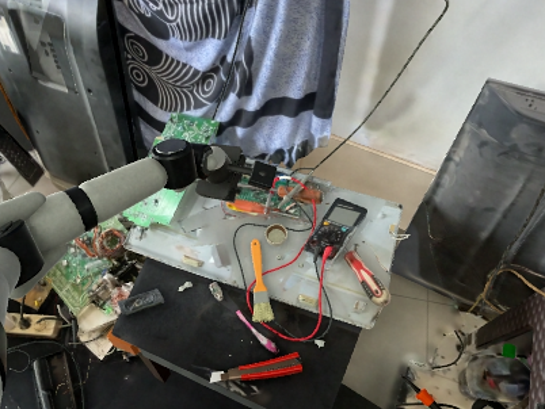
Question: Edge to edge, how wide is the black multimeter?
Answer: Around 71 mm

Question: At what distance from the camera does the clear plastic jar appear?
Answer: Around 1143 mm

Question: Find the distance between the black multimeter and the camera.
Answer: Around 927 mm

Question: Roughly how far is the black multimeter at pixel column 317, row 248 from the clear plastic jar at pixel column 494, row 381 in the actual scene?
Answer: Around 616 mm

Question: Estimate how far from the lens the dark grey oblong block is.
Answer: Around 972 mm

